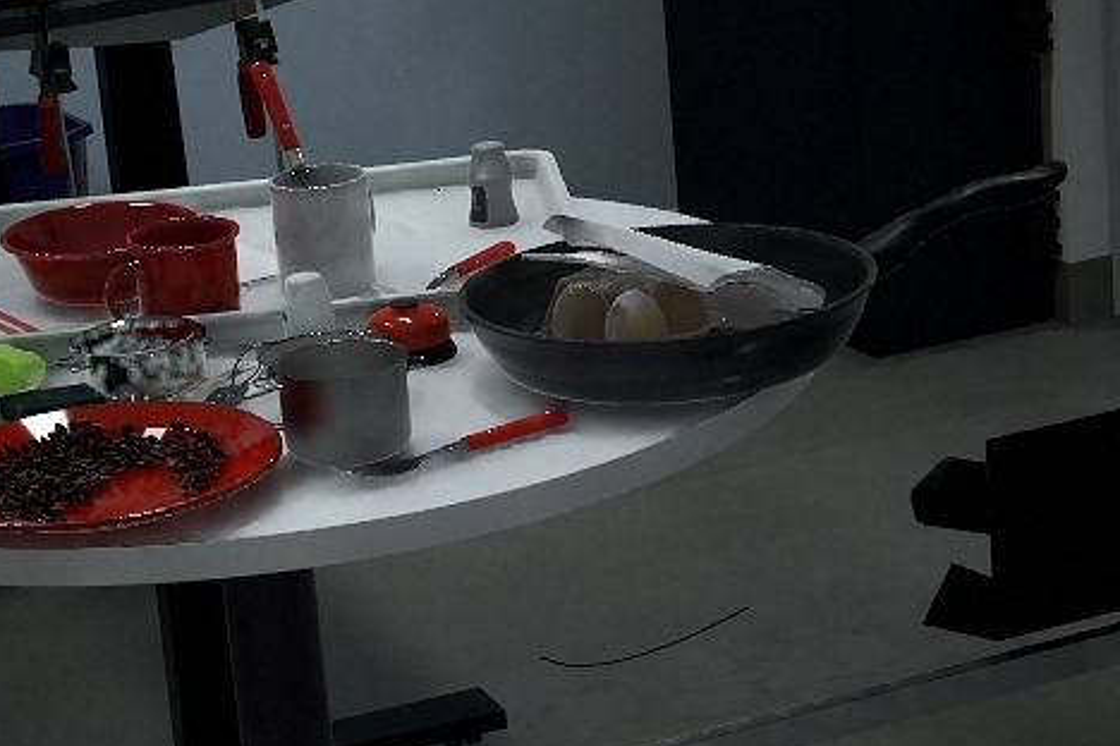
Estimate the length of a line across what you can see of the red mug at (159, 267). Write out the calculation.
Real span ≈ 9.7 cm
Edges: (112, 270), (236, 263)
Apparent span = √((236 - 112)² + (270 - 263)²) = 124 px
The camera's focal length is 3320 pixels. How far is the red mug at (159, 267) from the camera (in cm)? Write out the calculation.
Depth = focal length × real span / apparent span = 3320 × 9.7 / 124 = 259.7 cm
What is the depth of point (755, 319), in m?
2.464
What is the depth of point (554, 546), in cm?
418.2
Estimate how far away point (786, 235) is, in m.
2.561
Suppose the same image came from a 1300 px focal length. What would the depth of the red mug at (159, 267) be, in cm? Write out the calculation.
Depth = focal length × real span / apparent span = 1300 × 9.7 / 124 = 101.7 cm
